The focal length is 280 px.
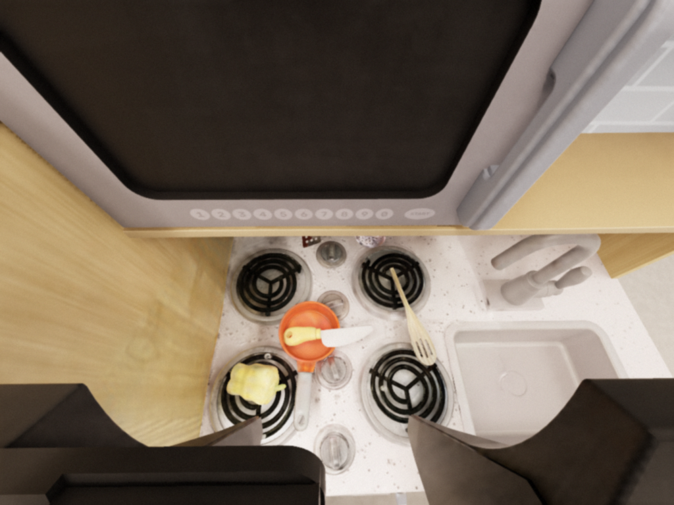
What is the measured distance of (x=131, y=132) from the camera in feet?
0.522

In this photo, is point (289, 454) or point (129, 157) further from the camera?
point (129, 157)

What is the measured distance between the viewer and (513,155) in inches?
5.98

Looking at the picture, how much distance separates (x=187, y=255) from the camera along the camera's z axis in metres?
0.339

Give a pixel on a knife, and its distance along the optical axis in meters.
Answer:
(336,335), 0.396 meters

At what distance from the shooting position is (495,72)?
136 mm

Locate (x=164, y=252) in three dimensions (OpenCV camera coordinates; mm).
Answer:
(-180, 0, 290)

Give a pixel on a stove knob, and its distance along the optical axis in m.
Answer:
(336, 451), 0.342 m

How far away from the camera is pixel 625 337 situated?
44.2 cm

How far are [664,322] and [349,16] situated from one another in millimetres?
1644

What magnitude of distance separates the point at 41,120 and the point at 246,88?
108mm

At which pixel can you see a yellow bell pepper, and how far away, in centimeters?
[263, 377], 33.6 centimeters

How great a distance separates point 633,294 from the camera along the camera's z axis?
1137 mm

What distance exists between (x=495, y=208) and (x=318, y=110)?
12.3cm

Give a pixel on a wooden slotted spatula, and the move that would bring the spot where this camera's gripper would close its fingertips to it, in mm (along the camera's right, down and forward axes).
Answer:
[414, 329], offset (117, 29, 276)

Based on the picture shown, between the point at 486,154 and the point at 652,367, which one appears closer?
the point at 486,154

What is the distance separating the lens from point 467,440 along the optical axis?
8.9cm

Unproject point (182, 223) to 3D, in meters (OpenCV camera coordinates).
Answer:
(-0.126, -0.024, 0.226)

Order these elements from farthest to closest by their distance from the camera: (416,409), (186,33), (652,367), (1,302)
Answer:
(652,367) > (416,409) > (1,302) > (186,33)

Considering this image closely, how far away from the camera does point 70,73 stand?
5.14 inches

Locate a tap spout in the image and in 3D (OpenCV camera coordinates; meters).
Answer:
[572,258], at (0.288, 0.008, 0.338)

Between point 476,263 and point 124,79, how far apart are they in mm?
520
